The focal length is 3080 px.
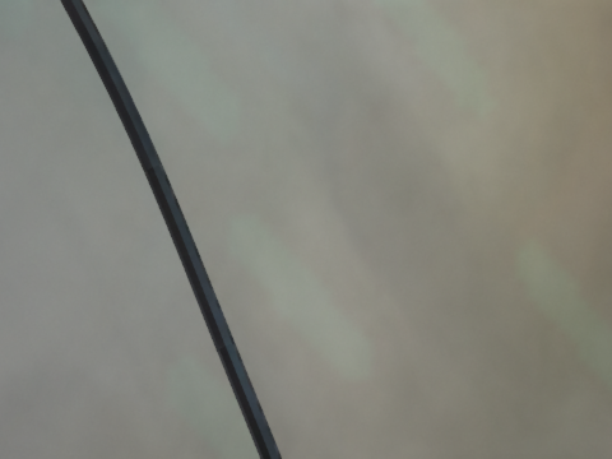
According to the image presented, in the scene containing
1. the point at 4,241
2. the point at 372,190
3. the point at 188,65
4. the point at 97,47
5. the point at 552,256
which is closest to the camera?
the point at 97,47

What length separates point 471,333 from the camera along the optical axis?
3.312 feet

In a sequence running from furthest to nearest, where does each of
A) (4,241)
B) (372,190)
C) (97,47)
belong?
(372,190) > (4,241) > (97,47)

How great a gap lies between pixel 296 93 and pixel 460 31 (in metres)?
0.083

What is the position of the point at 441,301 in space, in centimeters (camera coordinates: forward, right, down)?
(99.9, 4.4, 2.3)

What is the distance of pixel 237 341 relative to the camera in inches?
36.53

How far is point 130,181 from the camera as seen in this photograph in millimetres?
896

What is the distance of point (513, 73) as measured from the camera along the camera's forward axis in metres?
1.028

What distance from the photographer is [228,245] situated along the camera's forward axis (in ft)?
3.037

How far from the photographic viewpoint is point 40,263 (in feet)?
2.851

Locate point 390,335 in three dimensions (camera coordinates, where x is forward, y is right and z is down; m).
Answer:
(0.980, 0.027, 0.034)

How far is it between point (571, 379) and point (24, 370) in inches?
9.87

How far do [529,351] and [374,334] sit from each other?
0.260 ft

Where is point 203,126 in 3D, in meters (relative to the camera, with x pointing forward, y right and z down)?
(0.919, -0.031, -0.031)

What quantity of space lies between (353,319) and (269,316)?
39 millimetres

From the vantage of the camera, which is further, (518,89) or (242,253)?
(518,89)

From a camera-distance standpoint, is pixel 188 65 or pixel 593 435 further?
pixel 593 435

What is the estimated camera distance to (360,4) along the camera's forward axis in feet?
3.189

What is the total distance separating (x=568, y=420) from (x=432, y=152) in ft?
0.372

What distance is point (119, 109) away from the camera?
56.8 centimetres

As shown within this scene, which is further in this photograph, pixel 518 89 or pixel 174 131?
pixel 518 89

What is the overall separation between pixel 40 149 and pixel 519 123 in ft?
0.714

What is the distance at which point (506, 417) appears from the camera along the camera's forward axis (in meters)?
1.022
